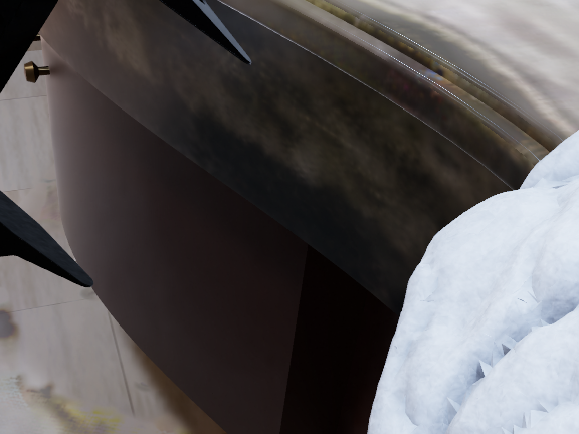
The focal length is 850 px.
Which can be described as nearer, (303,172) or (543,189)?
(543,189)

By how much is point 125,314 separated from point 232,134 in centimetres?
43.3

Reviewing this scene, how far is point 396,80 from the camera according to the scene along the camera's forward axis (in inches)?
18.55

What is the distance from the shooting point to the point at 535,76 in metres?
0.453

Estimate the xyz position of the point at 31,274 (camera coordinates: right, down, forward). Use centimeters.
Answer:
(-42.1, 9.4, 136.8)

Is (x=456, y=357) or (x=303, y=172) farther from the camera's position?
(x=303, y=172)

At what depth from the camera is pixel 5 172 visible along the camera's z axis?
1558mm

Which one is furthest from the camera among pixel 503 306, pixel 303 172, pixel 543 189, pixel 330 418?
pixel 330 418

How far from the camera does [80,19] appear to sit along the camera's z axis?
726 millimetres

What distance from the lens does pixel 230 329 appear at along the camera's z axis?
821mm

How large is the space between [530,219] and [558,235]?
29 millimetres

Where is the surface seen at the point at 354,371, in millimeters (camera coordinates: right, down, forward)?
(61, 145, 800)

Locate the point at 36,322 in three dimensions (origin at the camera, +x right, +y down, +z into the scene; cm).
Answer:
(-39.0, 16.4, 129.2)

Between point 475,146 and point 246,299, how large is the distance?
0.378 m

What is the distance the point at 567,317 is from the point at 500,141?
0.142 metres

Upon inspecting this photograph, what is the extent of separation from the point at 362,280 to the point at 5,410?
2.494ft

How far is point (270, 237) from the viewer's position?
70.7 centimetres

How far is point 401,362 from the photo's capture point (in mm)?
336

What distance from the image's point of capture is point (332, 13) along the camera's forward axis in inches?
19.79

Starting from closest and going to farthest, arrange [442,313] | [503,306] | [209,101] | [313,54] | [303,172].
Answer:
[503,306] → [442,313] → [313,54] → [303,172] → [209,101]

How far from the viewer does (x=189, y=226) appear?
79.3cm

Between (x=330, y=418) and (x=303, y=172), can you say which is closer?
(x=303, y=172)

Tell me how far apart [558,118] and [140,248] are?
0.555 m
